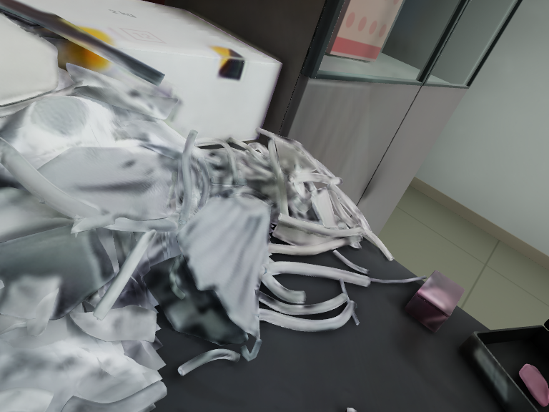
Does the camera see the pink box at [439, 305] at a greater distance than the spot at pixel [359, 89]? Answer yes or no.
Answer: no
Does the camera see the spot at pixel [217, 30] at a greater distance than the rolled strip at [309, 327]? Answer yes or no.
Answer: yes
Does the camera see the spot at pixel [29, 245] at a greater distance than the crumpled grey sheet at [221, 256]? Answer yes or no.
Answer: no
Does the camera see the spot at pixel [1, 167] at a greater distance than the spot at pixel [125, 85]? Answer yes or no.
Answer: no
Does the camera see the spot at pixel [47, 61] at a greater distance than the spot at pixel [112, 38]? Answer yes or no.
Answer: no
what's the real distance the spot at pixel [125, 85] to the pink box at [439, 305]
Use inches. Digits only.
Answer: 14.3
